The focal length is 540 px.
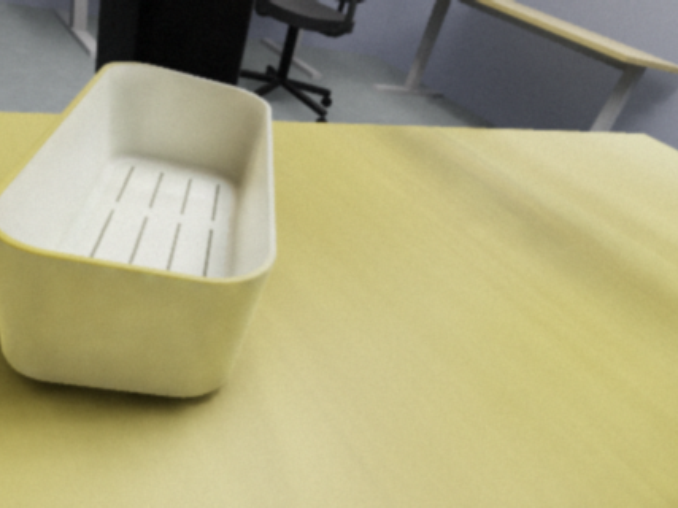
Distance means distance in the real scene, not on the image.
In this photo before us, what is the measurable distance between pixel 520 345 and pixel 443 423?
0.072m

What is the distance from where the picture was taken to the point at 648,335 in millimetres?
288

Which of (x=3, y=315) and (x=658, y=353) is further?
(x=658, y=353)

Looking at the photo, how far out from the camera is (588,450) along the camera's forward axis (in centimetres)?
20.1

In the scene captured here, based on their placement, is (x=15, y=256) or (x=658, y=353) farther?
(x=658, y=353)

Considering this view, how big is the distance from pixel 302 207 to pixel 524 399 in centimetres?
14.5

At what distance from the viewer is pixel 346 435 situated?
0.171 m

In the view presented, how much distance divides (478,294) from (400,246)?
4.7cm

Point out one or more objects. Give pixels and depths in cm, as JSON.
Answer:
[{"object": "white rectangular container", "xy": [142, 248], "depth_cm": 21.2}]

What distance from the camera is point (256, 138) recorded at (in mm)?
260

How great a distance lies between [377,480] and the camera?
0.161 meters

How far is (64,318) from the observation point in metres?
0.135

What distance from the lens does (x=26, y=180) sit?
0.153m

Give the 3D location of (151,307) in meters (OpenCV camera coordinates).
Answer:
(-0.047, 0.013, 0.136)

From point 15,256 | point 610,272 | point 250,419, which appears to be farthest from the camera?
point 610,272

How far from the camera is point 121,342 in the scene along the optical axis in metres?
0.142

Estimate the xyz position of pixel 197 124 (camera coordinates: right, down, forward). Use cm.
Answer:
(-7.0, -6.4, 26.7)

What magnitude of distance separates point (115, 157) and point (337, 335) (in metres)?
0.144
